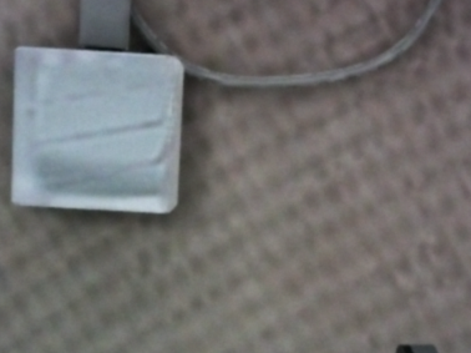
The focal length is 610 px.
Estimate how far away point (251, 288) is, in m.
0.22
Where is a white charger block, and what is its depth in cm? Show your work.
Pixel: (96, 146)
Edges: (12, 125), (180, 134)
Size in the image = sqrt((180 - 12)^2 + (134 - 125)^2) = 168 px
Actual size: about 5.2 cm
Depth = focal length * actual size / size in the image = 610 * 5.2 / 168 = 18.9 cm
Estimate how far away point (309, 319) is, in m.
0.23
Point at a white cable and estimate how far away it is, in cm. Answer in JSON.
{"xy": [221, 79], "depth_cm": 21.4}
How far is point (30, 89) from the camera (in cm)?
19.1
